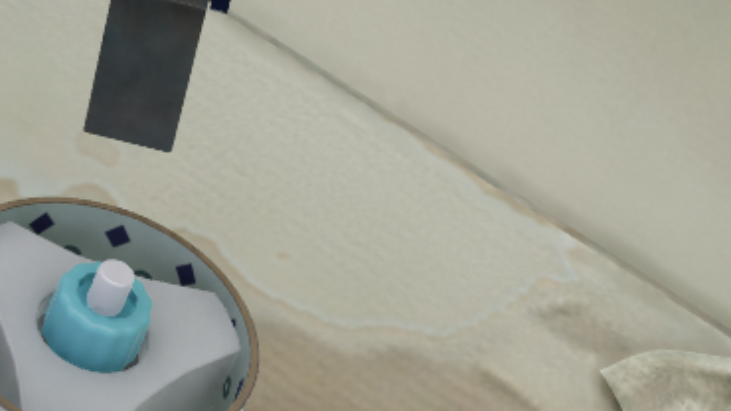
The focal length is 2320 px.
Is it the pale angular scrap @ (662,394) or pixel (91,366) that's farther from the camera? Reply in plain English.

That's the pale angular scrap @ (662,394).

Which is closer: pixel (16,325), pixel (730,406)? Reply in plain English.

Pixel (16,325) is closer to the camera.

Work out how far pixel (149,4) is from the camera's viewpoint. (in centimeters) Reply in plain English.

53.4 centimeters or so.

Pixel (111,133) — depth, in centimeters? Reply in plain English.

56.1 centimeters or so.

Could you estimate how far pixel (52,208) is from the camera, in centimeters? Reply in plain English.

About 57.4 centimeters.

